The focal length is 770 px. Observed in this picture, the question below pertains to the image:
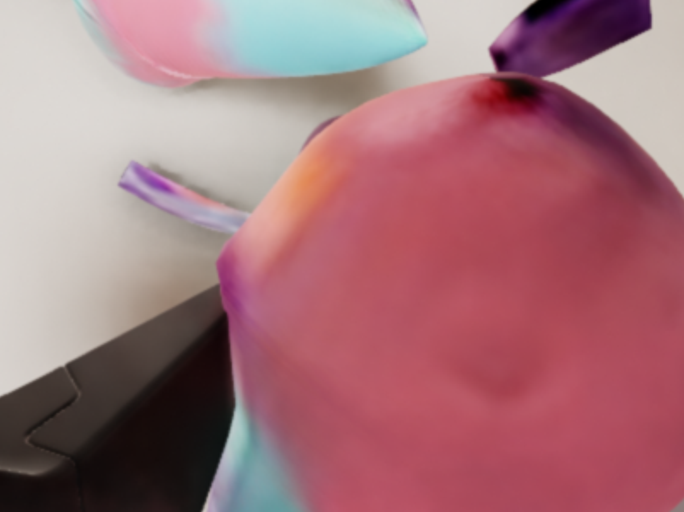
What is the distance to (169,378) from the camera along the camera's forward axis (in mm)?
79

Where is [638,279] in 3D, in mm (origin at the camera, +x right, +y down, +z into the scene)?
(31, 2, 78)

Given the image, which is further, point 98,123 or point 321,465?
point 98,123

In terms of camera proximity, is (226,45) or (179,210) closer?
(226,45)

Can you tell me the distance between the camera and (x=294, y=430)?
0.298ft

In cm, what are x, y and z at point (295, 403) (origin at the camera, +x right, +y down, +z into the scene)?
(-0.5, 1.7, 8.8)

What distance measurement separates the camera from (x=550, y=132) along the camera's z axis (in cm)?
8.2

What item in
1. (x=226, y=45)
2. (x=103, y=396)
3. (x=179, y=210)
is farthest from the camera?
(x=179, y=210)

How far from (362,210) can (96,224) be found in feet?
0.634

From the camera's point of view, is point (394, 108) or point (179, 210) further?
point (179, 210)

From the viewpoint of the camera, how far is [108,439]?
67 mm

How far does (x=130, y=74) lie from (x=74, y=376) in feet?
0.596

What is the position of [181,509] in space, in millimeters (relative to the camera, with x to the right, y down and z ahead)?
(-18, 29, 88)

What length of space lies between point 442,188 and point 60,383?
0.139ft

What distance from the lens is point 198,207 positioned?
0.253m

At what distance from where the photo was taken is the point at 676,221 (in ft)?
0.276

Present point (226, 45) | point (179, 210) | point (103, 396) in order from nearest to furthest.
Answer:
point (103, 396), point (226, 45), point (179, 210)

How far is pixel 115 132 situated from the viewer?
26.3 cm

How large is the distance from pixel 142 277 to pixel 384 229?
19.6 centimetres

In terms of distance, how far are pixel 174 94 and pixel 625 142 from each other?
0.699ft

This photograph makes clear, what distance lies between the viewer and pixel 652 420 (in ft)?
0.259

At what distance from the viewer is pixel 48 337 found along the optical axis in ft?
0.812

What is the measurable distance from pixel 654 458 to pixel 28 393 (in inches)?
2.48
